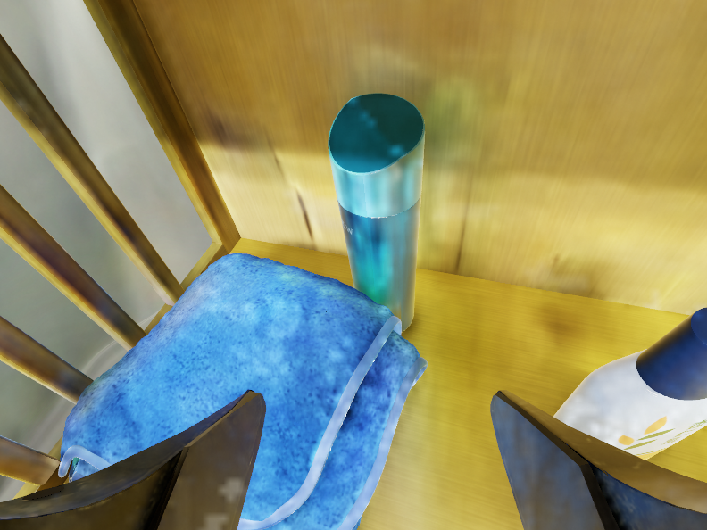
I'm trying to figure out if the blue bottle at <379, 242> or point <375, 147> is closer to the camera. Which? point <375, 147>
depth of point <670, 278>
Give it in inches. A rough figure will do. 11 inches
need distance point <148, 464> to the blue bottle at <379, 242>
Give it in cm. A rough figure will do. 17 centimetres
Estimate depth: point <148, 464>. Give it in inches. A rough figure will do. 3 inches
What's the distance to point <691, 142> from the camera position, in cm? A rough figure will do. 21 centimetres
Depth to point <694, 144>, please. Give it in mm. 212 millimetres
